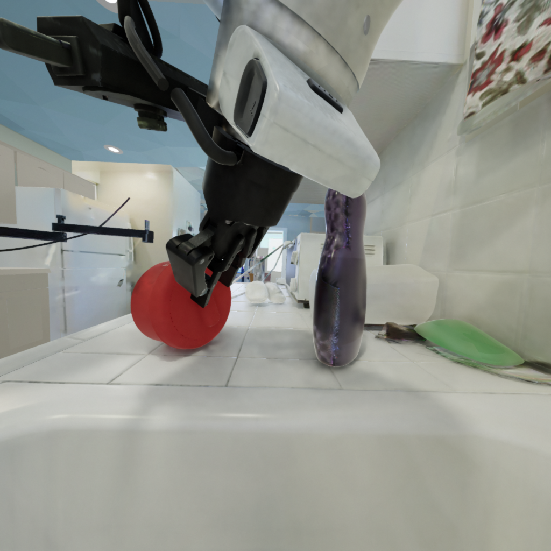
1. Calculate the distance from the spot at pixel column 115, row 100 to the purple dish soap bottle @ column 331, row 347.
26.7 cm.
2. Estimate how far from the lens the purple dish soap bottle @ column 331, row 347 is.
20.2 cm.
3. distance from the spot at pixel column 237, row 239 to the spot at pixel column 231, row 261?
2.6 cm.
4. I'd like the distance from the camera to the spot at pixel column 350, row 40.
8.5 cm.
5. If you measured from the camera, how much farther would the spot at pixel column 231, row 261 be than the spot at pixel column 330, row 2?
11.2 cm.
